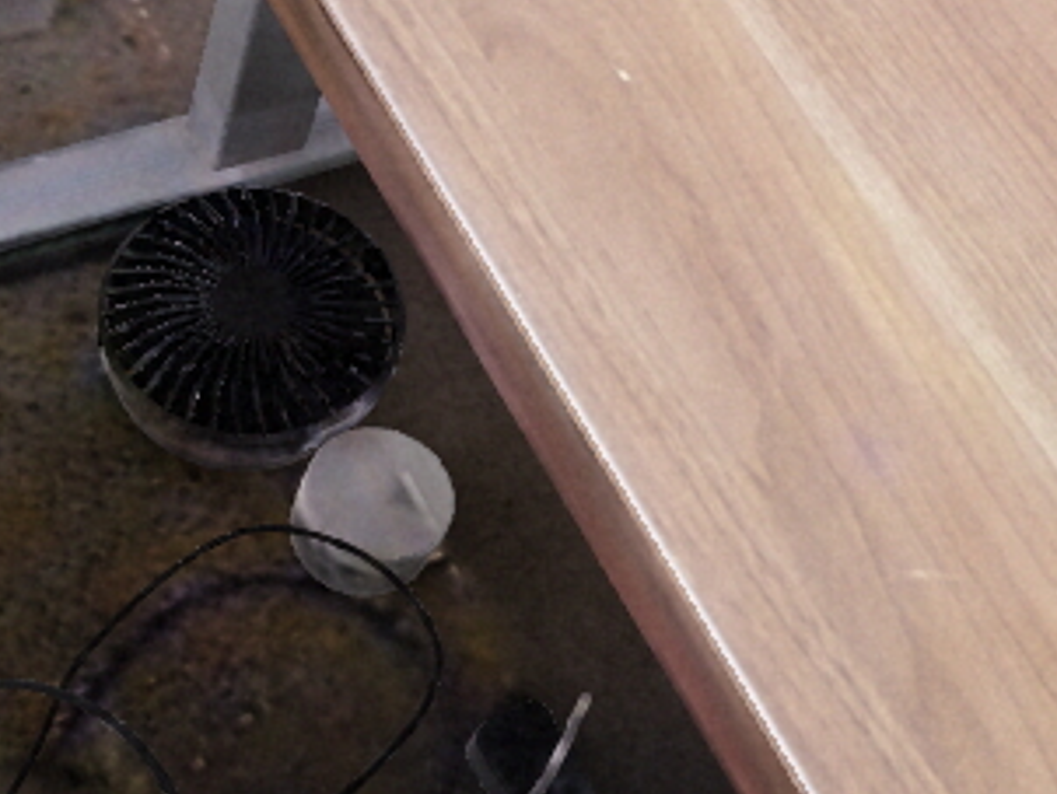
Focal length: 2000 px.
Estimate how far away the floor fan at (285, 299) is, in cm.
139.5
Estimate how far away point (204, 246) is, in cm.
138.4
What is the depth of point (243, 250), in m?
1.433
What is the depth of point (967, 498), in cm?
47.2
